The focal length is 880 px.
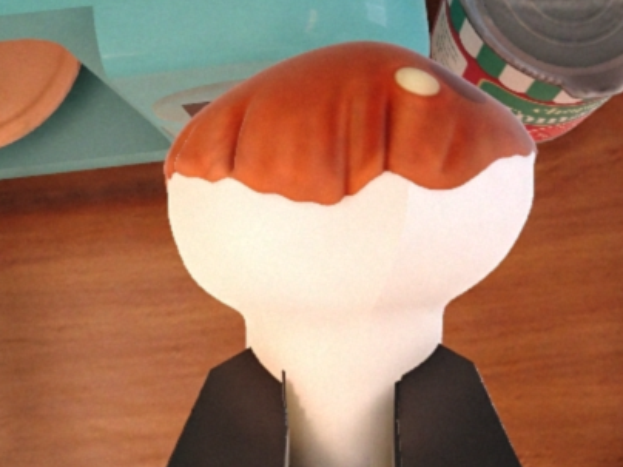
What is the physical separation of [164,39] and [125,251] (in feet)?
0.540

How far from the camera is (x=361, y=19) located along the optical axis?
171 mm

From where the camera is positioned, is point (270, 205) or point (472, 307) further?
point (472, 307)

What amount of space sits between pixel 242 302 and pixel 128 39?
0.070m

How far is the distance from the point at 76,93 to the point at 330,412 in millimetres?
220

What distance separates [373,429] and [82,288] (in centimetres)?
22.1

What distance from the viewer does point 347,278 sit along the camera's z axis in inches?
4.31

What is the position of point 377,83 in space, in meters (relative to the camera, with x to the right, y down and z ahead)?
(0.008, -0.019, 0.109)

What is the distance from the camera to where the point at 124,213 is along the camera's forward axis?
0.320 m

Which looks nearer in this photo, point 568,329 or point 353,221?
point 353,221

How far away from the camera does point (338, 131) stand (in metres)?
0.105

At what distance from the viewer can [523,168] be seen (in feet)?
0.373

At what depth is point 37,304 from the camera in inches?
12.56

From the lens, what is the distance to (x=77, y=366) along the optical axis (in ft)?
1.038

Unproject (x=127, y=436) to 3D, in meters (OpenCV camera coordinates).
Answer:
(-0.064, 0.071, 0.313)

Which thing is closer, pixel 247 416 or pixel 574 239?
pixel 247 416

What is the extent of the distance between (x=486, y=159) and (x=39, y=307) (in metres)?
0.245

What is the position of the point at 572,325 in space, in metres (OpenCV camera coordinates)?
(0.093, 0.033, 0.310)

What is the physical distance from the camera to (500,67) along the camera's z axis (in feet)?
0.798

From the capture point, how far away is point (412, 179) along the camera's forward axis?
4.09 inches
